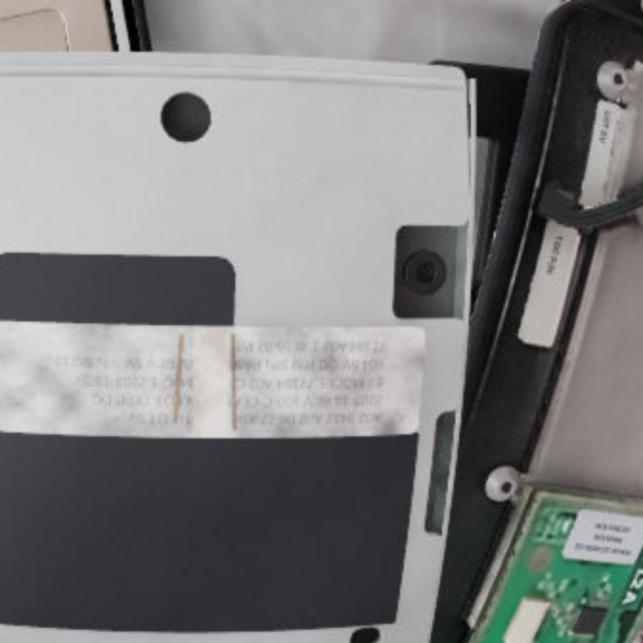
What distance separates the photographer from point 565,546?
0.549 ft

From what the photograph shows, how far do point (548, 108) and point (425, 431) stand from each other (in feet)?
0.295

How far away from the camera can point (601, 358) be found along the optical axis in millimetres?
165

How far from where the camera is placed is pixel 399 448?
0.093 metres

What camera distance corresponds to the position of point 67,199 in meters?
0.080

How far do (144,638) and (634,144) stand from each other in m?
0.138

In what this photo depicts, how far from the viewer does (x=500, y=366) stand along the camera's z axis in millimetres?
161

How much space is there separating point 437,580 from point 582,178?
0.096 meters

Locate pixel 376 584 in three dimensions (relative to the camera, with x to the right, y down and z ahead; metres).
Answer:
(0.008, 0.035, 0.096)

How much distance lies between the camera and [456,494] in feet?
0.543

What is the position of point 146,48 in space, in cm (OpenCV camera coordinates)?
(-3.8, -6.0, 15.6)

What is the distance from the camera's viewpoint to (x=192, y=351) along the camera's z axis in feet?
0.280

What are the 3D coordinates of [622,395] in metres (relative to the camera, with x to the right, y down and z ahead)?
(0.071, 0.018, 0.168)

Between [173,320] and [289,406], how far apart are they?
17 mm

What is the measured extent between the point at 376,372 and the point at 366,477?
0.044 feet

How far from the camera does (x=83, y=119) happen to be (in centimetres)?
7.9

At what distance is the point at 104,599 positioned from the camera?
0.292ft
